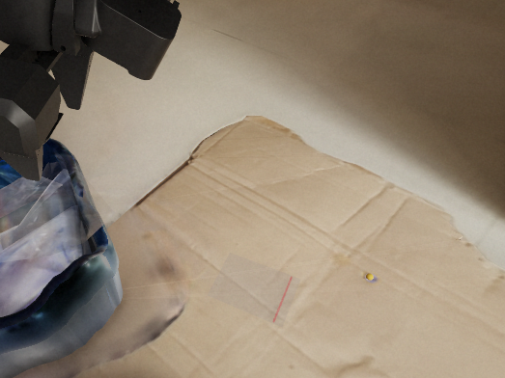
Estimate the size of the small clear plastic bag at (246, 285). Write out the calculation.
Real span ≈ 7.8 cm
Endpoints: (217, 274), (291, 303)
Span in pixels = √((291 - 217)² + (303 - 274)²) = 79 px
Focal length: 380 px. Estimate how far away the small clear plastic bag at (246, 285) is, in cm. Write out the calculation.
Depth = focal length × real span / span in pixels = 380 × 7.8 / 79 = 37.5 cm
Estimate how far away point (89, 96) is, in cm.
64.8
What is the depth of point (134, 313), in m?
0.383
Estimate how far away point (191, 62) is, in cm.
68.8
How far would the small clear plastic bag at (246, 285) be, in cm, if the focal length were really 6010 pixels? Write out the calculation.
Depth = focal length × real span / span in pixels = 6010 × 7.8 / 79 = 593.4 cm
